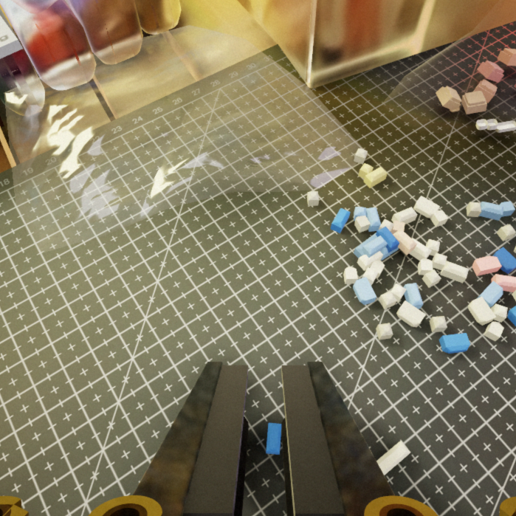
<question>How distant is the pink brick at (506, 284) from the gripper fingertips?
[A] 0.02 m [B] 0.03 m [C] 0.05 m [D] 0.09 m</question>
<answer>D</answer>
<question>to point at the empty clear bag at (128, 150) how must the gripper move in left right and up down
[A] right by 0.05 m; down by 0.08 m [B] left by 0.05 m; up by 0.08 m [C] right by 0.05 m; up by 0.08 m [D] left by 0.05 m; down by 0.08 m</question>
<answer>B</answer>
<question>Vertically, in the tool's frame, how far is it from the tool tip's line to the white brick at (480, 310)?
[A] up by 0.02 m [B] down by 0.02 m</question>
<answer>A</answer>
<question>How would the gripper need to translate, in its own coordinates, for its tips to touch the dark blue brick at (502, 252)?
[A] right by 0.09 m; down by 0.04 m; forward by 0.04 m [B] right by 0.09 m; up by 0.04 m; forward by 0.04 m [C] left by 0.09 m; down by 0.04 m; forward by 0.04 m [D] left by 0.09 m; up by 0.04 m; forward by 0.04 m</question>
<answer>B</answer>
<question>Compute the displacement from the fingertips to the pale pink brick at (405, 248) in the end-effector frame.
[A] left by 0.05 m; up by 0.04 m; forward by 0.04 m [B] left by 0.05 m; down by 0.04 m; forward by 0.04 m [C] right by 0.05 m; up by 0.04 m; forward by 0.04 m [D] right by 0.05 m; down by 0.04 m; forward by 0.04 m</question>
<answer>C</answer>
<question>How far the fingers are from point (67, 287)?
[A] 0.02 m [B] 0.08 m [C] 0.01 m [D] 0.04 m</question>
<answer>B</answer>
<question>What's the approach distance from the fingertips to the empty clear bag at (128, 150)?
[A] 0.05 m [B] 0.01 m [C] 0.02 m [D] 0.03 m</question>
<answer>A</answer>
